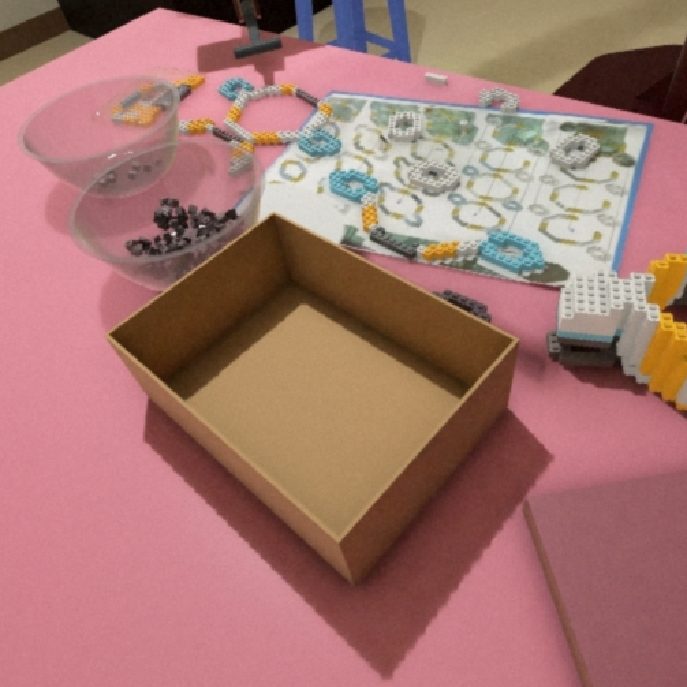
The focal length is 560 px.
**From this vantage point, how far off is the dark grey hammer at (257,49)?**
563 millimetres.

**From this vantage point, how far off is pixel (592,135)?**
469 millimetres.

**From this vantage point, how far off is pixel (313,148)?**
498 millimetres.

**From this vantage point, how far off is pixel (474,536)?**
272 millimetres.

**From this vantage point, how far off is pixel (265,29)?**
2100 millimetres.

